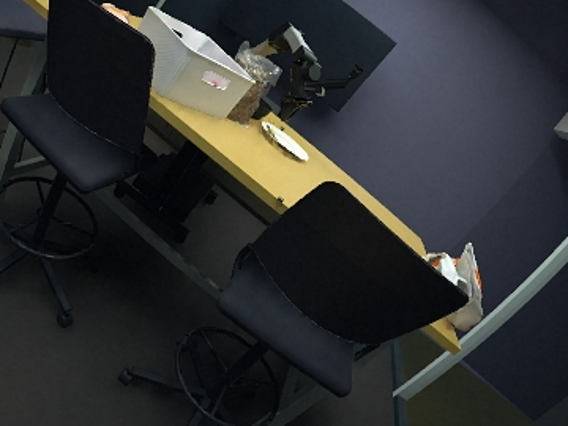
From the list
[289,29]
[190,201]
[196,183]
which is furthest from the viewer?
[196,183]

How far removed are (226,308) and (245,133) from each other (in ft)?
1.920

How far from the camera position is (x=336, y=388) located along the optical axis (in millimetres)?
1004

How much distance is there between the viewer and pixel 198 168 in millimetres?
2791

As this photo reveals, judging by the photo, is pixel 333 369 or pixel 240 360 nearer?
pixel 333 369

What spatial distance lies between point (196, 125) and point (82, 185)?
1.199 ft

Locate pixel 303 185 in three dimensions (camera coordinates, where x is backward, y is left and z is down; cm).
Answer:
(-123.6, -6.3, -8.9)

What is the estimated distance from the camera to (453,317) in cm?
110.6

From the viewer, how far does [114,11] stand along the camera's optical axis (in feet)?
3.972

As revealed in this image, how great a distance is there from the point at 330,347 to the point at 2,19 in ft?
5.876

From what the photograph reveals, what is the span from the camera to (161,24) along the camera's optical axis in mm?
1023

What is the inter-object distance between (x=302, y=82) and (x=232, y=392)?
4.179 feet

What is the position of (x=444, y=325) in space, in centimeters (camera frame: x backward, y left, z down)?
(-108.5, -49.2, 34.8)

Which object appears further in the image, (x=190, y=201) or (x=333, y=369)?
(x=190, y=201)

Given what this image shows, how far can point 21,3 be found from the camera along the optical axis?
4.591 ft

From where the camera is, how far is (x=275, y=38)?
1.513m

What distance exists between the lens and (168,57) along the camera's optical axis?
3.208 feet

